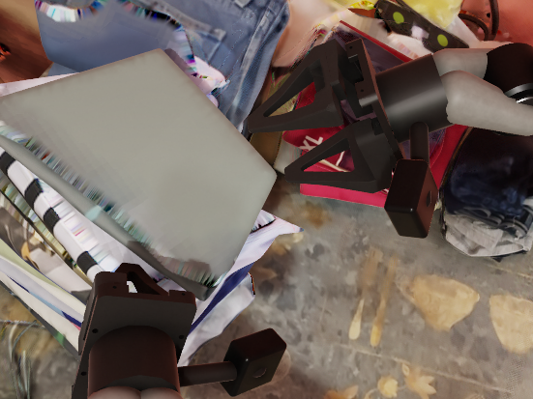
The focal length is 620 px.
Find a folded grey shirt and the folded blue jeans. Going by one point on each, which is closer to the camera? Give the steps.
Folded grey shirt: at (143, 179), depth ≈ 52.7 cm
Folded blue jeans: at (230, 91), depth ≈ 66.6 cm
Depths: 52.7 < 66.6
Closer to the camera: folded grey shirt
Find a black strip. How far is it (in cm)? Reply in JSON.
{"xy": [431, 40], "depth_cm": 90.5}
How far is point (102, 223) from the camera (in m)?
0.512
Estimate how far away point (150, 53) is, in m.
0.577
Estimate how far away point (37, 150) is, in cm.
51.8
